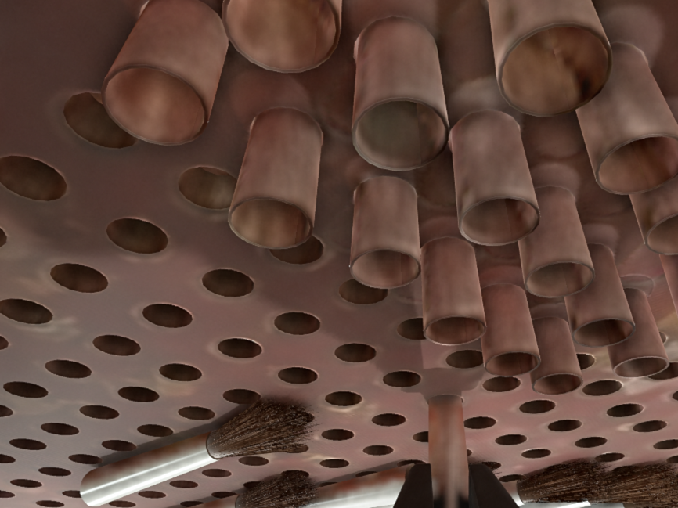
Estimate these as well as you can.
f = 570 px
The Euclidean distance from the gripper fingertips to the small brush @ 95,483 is 8.6 centimeters.
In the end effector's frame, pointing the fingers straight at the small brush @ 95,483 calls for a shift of 8.0 centimeters to the left and 2.2 centimeters down.
